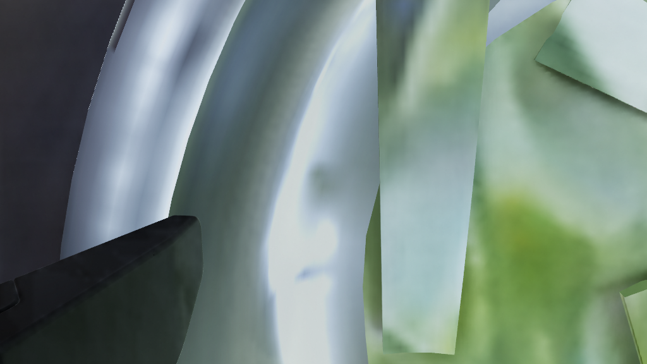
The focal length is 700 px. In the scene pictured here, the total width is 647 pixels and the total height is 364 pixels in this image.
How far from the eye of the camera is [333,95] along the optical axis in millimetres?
178

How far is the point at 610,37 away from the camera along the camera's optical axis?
0.153 meters

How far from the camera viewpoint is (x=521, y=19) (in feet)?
0.603

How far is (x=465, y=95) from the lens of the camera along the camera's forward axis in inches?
5.78

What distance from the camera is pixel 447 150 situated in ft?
0.497

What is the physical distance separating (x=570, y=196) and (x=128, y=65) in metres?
0.104

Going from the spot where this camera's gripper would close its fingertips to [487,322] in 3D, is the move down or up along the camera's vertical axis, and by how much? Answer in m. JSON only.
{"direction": "down", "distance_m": 0.023}

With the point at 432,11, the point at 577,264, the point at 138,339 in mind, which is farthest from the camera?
the point at 577,264

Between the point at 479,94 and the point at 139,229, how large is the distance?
0.259 ft

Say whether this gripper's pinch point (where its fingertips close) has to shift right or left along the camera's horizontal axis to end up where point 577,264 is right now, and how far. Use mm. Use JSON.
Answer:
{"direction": "right", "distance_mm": 43}

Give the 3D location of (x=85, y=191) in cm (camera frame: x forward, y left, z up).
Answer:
(11.1, 3.8, -0.1)

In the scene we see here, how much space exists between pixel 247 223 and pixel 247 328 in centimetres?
2.7

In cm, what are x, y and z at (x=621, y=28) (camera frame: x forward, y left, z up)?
(15.2, -6.5, 3.3)

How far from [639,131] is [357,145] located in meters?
0.070

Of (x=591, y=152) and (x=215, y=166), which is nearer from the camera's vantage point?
(x=215, y=166)

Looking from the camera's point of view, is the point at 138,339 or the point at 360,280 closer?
the point at 138,339

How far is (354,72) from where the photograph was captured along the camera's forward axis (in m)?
0.179

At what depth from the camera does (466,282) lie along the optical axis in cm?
17.4

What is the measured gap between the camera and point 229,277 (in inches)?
5.68

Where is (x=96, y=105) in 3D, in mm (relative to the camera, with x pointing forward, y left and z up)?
(109, 35, 12)

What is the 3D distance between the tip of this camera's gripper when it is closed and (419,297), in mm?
58

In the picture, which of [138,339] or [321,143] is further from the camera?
[321,143]

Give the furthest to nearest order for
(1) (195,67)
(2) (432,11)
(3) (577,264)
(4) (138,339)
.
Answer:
(3) (577,264) → (2) (432,11) → (1) (195,67) → (4) (138,339)

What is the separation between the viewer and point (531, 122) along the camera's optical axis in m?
0.162

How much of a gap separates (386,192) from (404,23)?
0.120 feet

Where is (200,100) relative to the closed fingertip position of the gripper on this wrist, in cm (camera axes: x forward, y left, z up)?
(0.3, 3.7, 2.5)
